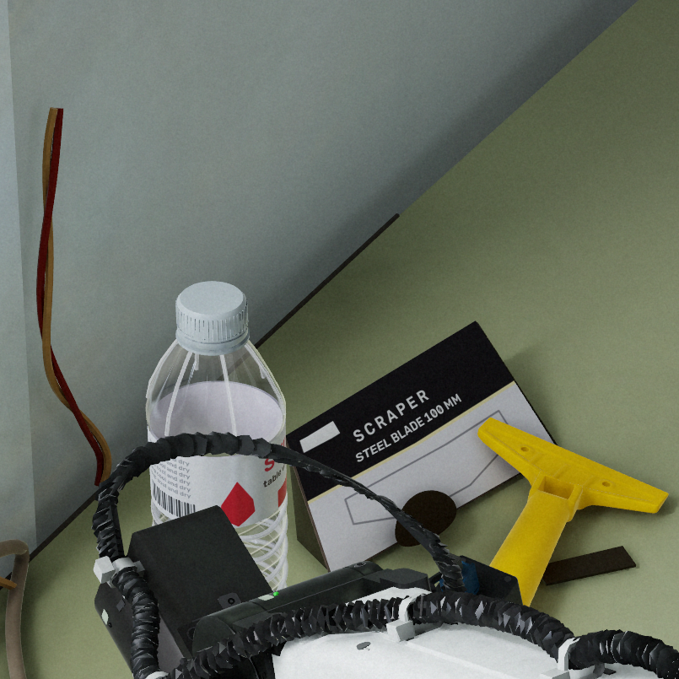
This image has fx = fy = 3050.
* **viewer distance to the surface at column 498, row 95:** 203 cm
* **depth to the blade at column 590, row 568:** 155 cm
* **distance from camera to the surface at column 197, row 88:** 164 cm
